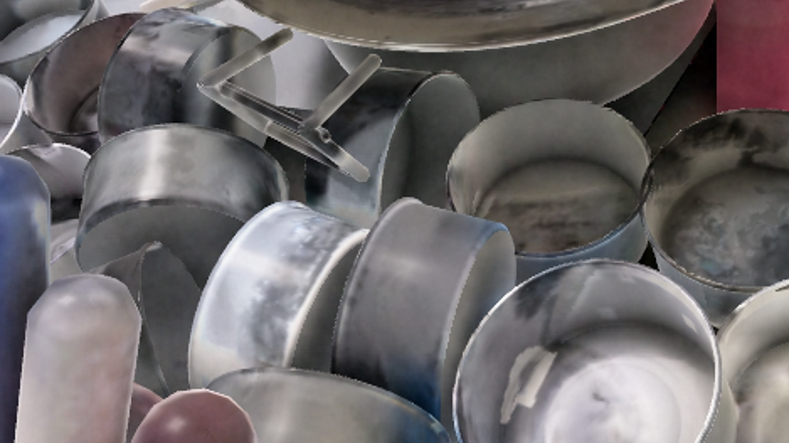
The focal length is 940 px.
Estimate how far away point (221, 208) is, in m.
0.178
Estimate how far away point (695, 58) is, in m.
0.233
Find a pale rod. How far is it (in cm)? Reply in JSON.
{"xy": [69, 349], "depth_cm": 10.1}
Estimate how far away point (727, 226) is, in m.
0.193
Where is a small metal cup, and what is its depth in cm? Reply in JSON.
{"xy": [609, 342], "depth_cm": 16.4}
